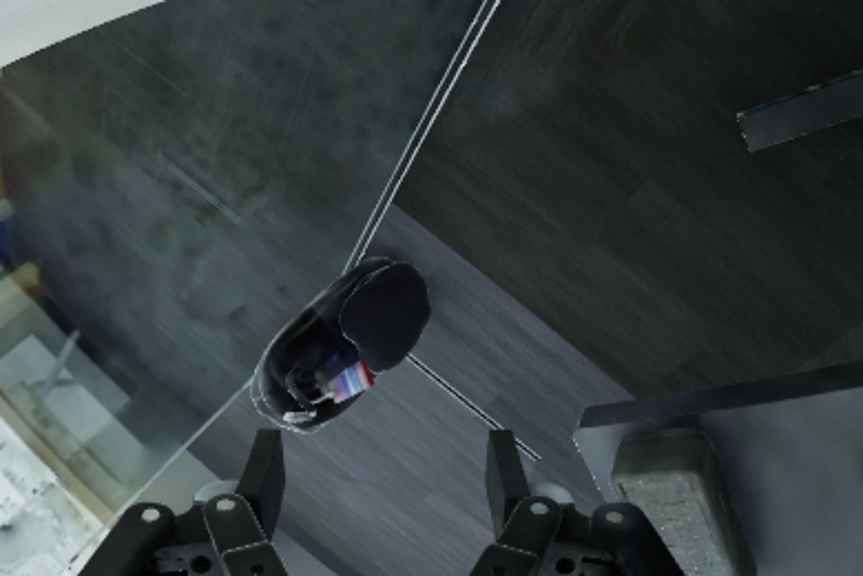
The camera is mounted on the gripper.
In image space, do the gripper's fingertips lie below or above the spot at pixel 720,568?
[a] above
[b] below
a
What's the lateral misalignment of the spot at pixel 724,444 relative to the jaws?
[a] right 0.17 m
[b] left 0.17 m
a
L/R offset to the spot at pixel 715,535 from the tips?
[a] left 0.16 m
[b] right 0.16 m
b
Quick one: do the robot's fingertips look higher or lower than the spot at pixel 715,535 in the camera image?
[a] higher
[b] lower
a
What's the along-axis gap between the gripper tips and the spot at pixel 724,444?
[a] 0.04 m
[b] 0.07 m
b
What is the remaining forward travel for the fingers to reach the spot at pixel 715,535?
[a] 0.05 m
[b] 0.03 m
a
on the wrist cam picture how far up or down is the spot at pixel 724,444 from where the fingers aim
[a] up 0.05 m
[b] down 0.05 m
b
